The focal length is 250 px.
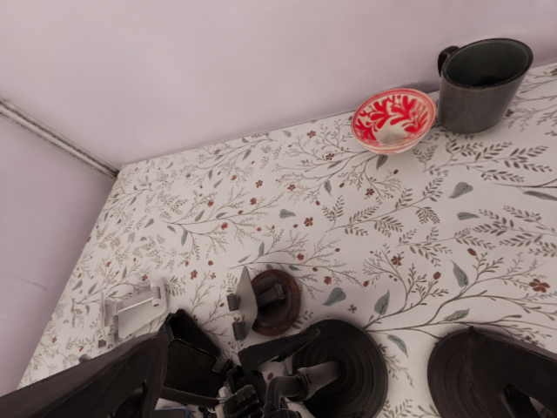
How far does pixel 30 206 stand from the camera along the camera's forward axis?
2.011 ft

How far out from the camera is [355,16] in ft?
1.190

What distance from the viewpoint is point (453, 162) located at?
0.358 meters

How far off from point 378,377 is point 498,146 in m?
0.345

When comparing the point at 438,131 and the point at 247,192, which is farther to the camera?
the point at 247,192

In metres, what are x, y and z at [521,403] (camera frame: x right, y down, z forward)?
(0.060, 0.048, 0.061)

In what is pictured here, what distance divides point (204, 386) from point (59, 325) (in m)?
0.440

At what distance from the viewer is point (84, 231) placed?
2.357ft

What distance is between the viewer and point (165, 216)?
0.566 metres

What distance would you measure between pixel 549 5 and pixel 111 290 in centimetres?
87.3

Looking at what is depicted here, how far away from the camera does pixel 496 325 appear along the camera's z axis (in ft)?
0.863

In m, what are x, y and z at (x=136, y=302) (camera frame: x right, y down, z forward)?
(-0.251, 0.165, 0.432)

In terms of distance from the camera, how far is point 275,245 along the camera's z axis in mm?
416

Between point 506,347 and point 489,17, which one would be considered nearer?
point 506,347

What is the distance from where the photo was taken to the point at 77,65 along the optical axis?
1.558 feet

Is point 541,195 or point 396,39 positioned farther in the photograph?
point 396,39

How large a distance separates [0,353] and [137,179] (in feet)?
1.576

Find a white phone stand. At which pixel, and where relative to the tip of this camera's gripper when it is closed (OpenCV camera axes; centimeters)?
(140, 312), offset (-26.9, 14.8, 38.3)

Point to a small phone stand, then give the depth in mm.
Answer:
(271, 315), 356 mm
